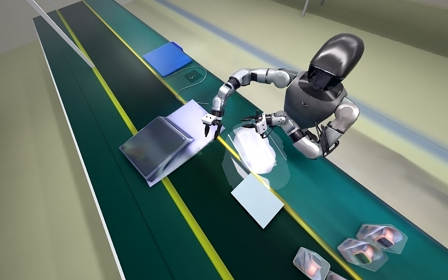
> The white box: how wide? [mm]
I'd put it at 140 millimeters.
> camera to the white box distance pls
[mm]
It's 667 millimeters away.
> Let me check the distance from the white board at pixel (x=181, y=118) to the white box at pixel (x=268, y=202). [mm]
About 696 millimeters apart.
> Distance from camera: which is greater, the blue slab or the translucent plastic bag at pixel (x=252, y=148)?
The blue slab is more distant.
